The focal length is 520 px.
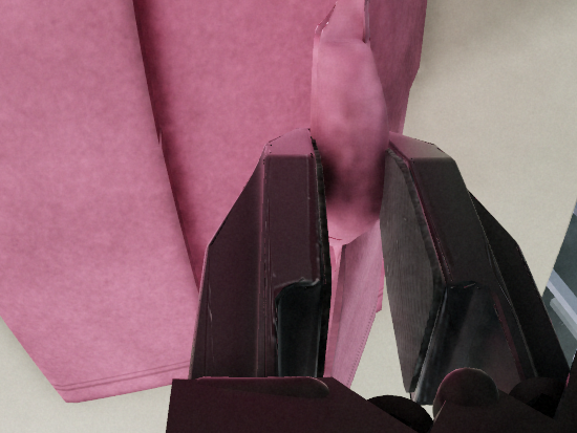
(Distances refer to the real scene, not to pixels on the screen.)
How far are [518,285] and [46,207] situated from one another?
148 millimetres

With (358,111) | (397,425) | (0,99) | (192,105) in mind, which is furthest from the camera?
(192,105)

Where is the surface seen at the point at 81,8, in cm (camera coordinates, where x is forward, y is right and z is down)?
(12.4, -5.6, -5.4)

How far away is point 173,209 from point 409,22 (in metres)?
0.099

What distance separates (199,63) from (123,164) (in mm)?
40

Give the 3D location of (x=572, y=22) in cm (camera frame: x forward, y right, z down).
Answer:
(18.6, 12.0, -7.9)

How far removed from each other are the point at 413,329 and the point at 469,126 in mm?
158

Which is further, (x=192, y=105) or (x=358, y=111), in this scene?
(x=192, y=105)

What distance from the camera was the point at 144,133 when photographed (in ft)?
0.508

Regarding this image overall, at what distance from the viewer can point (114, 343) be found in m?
0.217

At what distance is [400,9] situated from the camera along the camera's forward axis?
0.121m

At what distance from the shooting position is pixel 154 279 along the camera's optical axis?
0.648ft

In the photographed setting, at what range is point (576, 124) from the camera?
22.9 cm

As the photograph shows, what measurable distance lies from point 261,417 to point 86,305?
0.620 ft

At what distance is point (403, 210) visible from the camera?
76 millimetres

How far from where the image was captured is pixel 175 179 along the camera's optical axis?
175mm

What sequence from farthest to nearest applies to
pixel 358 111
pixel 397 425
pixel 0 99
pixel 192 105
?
pixel 192 105 → pixel 0 99 → pixel 358 111 → pixel 397 425

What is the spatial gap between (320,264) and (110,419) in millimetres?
268

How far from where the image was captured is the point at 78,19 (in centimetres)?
12.5

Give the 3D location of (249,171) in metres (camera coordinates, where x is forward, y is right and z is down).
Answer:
(0.182, -0.014, -0.016)

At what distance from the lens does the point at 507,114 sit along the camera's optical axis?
0.210 metres
